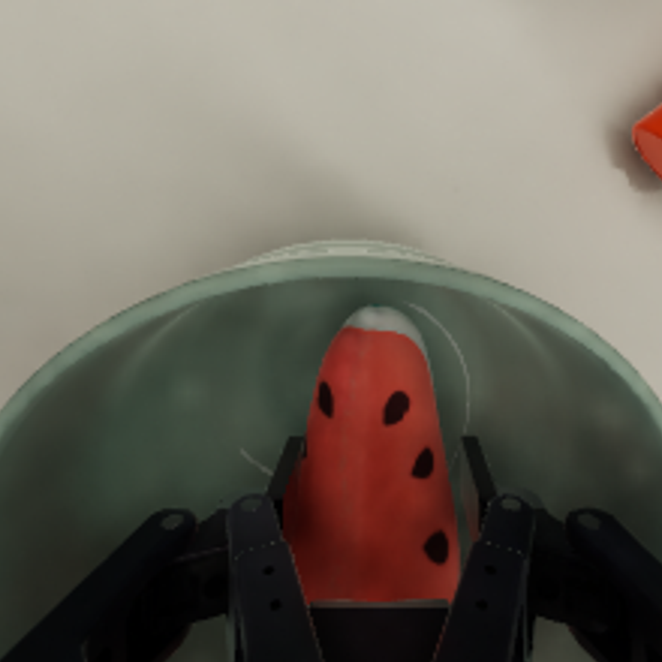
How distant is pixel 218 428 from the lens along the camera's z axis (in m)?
0.20

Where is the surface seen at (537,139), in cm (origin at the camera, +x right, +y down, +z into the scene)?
(7.6, -7.2, 15.2)

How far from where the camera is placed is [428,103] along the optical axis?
14.7 centimetres

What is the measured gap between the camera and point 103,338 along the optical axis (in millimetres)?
98

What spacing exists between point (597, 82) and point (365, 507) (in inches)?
6.17

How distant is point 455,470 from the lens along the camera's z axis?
206mm

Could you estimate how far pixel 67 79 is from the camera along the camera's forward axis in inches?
5.86

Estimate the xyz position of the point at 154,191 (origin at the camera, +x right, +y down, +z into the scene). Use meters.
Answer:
(-0.062, -0.056, 0.171)

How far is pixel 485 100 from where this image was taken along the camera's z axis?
0.14 metres

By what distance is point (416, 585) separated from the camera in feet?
0.54

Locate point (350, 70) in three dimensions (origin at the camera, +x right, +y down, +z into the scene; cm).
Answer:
(0.6, -9.1, 14.1)

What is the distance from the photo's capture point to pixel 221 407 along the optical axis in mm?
201

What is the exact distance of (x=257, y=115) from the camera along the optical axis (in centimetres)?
15.3
